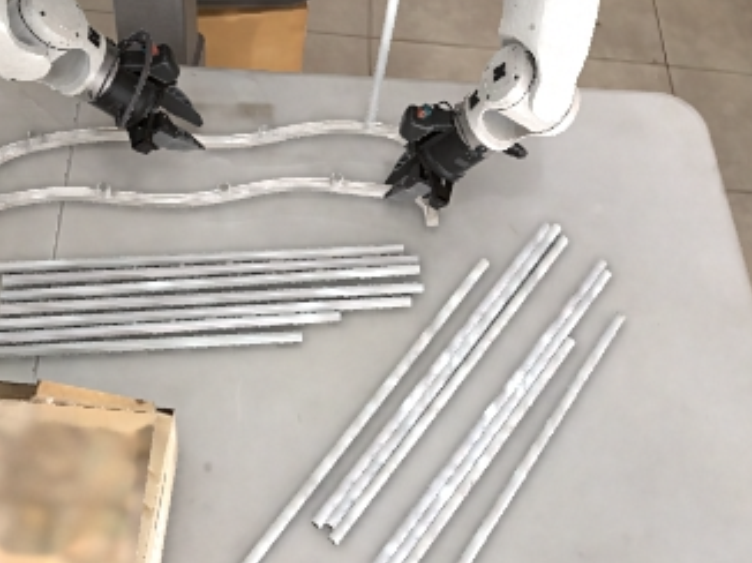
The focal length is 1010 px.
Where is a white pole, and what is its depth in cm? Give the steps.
Pixel: (47, 280)
Edges: (2, 280), (419, 258)
Size in the image = √((419 - 2)² + (280 - 258)²) = 418 px
True size ≈ 49.3 cm
Depth = focal length · true size / size in the image = 1010 · 49.3 / 418 = 119.1 cm
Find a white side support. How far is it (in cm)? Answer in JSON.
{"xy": [35, 141], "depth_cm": 126.9}
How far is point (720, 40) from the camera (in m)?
2.634
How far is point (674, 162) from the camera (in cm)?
143.8
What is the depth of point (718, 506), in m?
1.155
